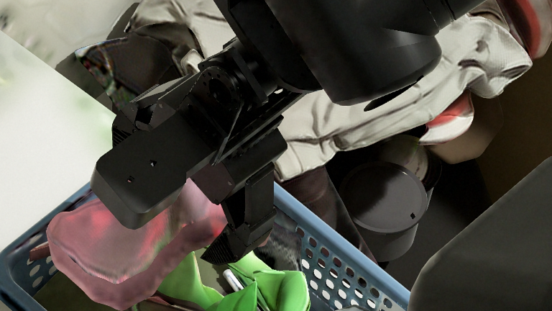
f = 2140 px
Next, the distance between the slim rounded stick at x=236, y=288 and the surface at x=208, y=19. (in centimeters)
Answer:
roughly 39 cm
Distance, the surface at x=155, y=188 to the surface at x=331, y=257? (in centimeters)
Answer:
roughly 29 cm
Along the viewing direction, how far away is the slim rounded stick at x=236, y=288? (in centimeters)
Answer:
roughly 167 cm
camera to the surface at x=121, y=160 distance pls
(in centimeters)
Answer:
roughly 139 cm
Determine the distance from the surface at x=422, y=15 to the surface at x=120, y=294. (in centimeters)
Answer:
roughly 36 cm
What's the straight distance from the surface at x=121, y=160 over to the surface at x=463, y=33? (in centimeters)
Answer:
roughly 66 cm
Compute the depth of the surface at x=463, y=33 in camera coordinates. (in centimeters)
Answer:
roughly 198 cm
Check which of the surface at x=422, y=15 and the surface at x=208, y=19 is farther from the camera.
Answer:
the surface at x=208, y=19
